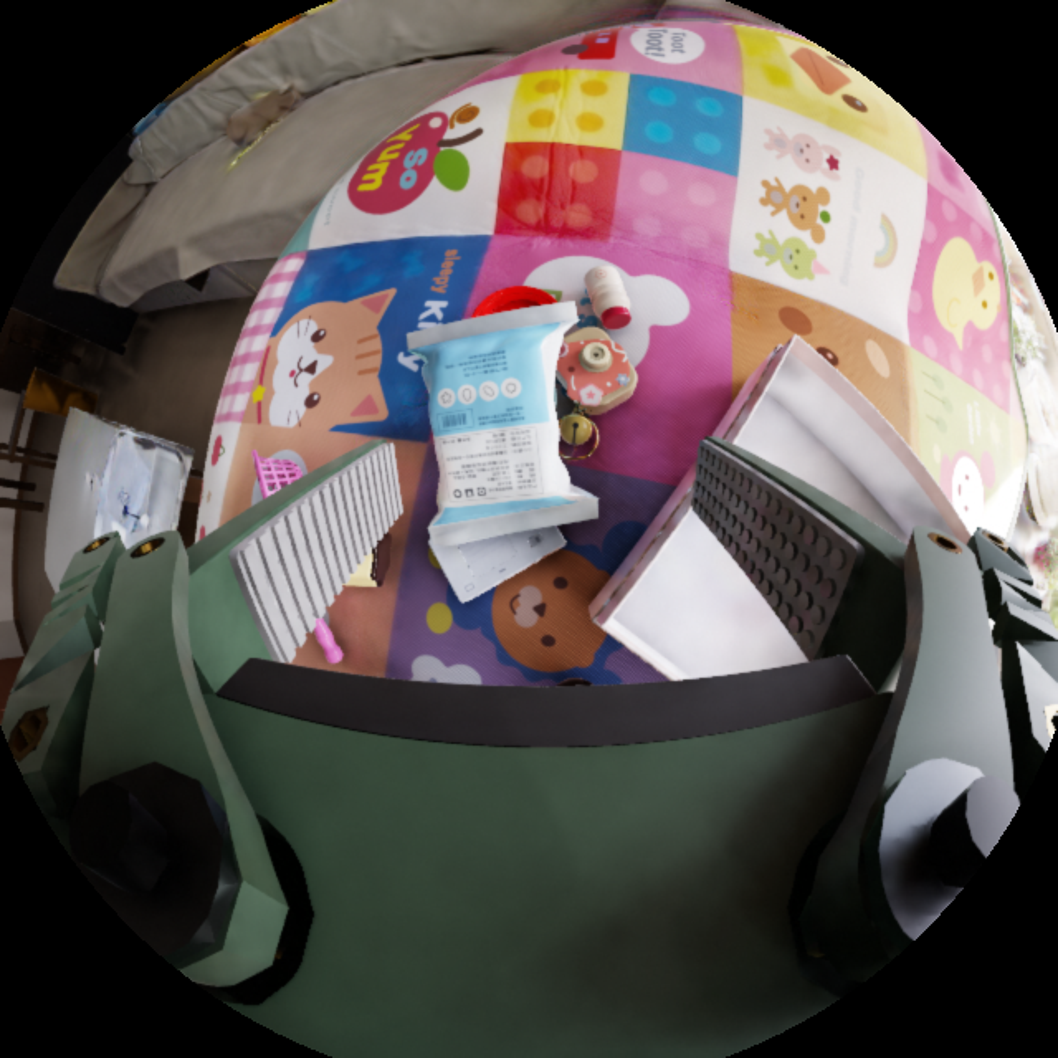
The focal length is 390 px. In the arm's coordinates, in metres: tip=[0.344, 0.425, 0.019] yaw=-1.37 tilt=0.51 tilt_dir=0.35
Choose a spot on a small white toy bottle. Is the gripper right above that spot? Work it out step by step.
Small white toy bottle: pixel (604, 293)
Spot straight below the gripper: (557, 495)
Gap right in the picture ~ 0.033 m
Gap up in the picture ~ 0.144 m
Picture right, in the arm's axes = (cos(yaw), sin(yaw)) = (cos(-1.37), sin(-1.37)) = (0.199, -0.980)
Picture up, in the arm's axes = (-sin(yaw), cos(yaw)) = (0.980, 0.199)
Move = gap right * picture right + gap up * picture up = 0.033 * (0.199, -0.980) + 0.144 * (0.980, 0.199) = (0.148, -0.004) m
Target = tip + move = (0.344, 0.425) + (0.148, -0.004) = (0.492, 0.421) m
Distance to move = sqrt(0.148**2 + (-0.004)**2) = 0.148 m
Lined up (within 0.02 m)? 0.148 >= 0.02, so no
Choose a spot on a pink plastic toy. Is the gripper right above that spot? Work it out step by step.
Pink plastic toy: pixel (260, 471)
Spot straight below the gripper: (557, 495)
Gap right in the picture ~ -0.182 m
Gap up in the picture ~ 0.020 m
Picture right, in the arm's axes = (cos(yaw), sin(yaw)) = (cos(-1.37), sin(-1.37)) = (0.199, -0.980)
Picture up, in the arm's axes = (-sin(yaw), cos(yaw)) = (0.980, 0.199)
Move = gap right * picture right + gap up * picture up = -0.182 * (0.199, -0.980) + 0.020 * (0.980, 0.199) = (-0.017, 0.182) m
Target = tip + move = (0.344, 0.425) + (-0.017, 0.182) = (0.327, 0.607) m
Distance to move = sqrt((-0.017)**2 + 0.182**2) = 0.183 m
Lined up (within 0.02 m)? 0.183 >= 0.02, so no
